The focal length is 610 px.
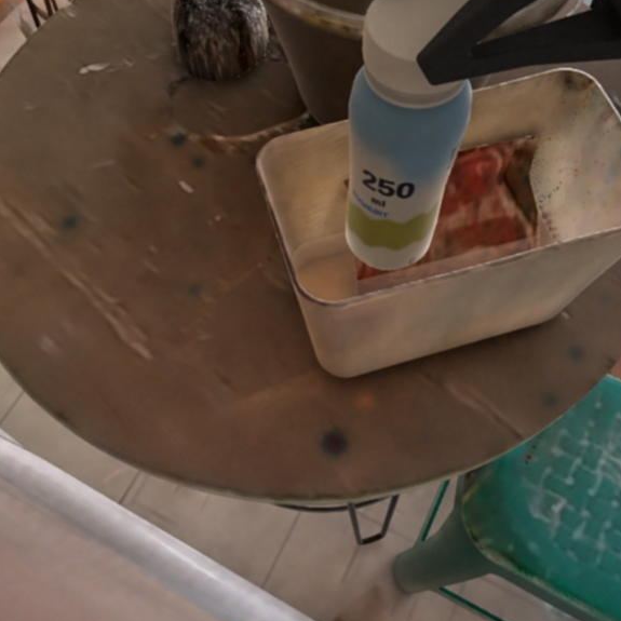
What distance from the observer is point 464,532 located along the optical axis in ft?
2.198

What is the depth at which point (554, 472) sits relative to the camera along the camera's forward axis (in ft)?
2.141

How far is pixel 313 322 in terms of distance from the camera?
12.66 inches

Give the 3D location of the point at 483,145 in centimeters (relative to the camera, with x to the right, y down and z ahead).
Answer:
(11.0, -10.5, 38.8)

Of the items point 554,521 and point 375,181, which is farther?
point 554,521

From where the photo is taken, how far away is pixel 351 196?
292 mm

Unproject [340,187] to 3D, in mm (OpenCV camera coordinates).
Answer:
(19, -78, 387)

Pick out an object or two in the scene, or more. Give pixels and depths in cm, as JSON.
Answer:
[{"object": "cream rectangular tub", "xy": [581, 178], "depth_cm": 37.7}]

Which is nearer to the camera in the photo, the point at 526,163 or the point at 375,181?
the point at 375,181

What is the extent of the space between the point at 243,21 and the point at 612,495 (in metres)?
0.593

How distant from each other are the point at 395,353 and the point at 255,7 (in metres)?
0.360

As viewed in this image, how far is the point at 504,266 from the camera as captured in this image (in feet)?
0.990

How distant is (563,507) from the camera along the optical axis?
2.091 ft

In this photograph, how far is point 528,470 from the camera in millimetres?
654

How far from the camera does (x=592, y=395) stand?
0.686 meters

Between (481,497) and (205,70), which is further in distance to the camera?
(481,497)

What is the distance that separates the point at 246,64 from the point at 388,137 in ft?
1.190

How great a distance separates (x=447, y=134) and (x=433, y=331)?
0.158 m
